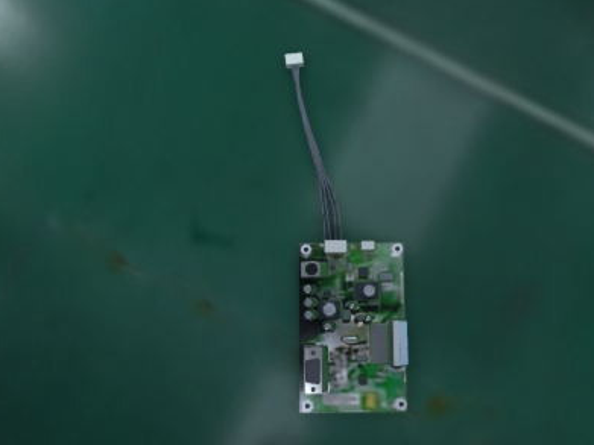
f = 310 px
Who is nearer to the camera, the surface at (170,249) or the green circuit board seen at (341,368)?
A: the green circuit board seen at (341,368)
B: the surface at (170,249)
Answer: A: the green circuit board seen at (341,368)
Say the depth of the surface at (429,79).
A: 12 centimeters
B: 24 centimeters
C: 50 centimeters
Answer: B: 24 centimeters
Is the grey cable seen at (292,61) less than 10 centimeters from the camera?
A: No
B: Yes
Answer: A: No
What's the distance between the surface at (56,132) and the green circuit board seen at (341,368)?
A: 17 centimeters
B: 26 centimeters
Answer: B: 26 centimeters
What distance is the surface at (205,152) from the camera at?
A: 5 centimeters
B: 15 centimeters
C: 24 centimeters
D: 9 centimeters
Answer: C: 24 centimeters
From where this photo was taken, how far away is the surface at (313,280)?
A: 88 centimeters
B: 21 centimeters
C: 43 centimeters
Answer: B: 21 centimeters
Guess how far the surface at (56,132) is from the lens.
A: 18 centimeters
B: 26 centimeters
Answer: B: 26 centimeters
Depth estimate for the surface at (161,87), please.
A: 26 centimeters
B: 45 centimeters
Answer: A: 26 centimeters
